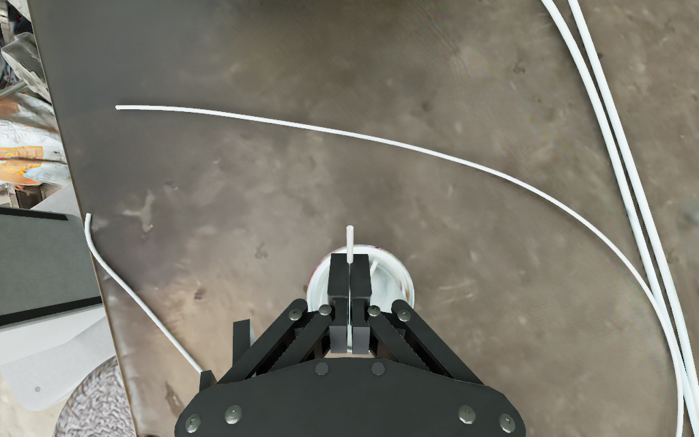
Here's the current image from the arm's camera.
- Looking at this frame, how far are the fingertips from the long thin white strand at (523, 184)?
- About 137 mm
- Sideways move to line up with the long white tube at (619, 136), please.
- 174 mm right
- How much more forward travel do the fingers need to be level with the long white tube at (619, 136)?
- About 106 mm
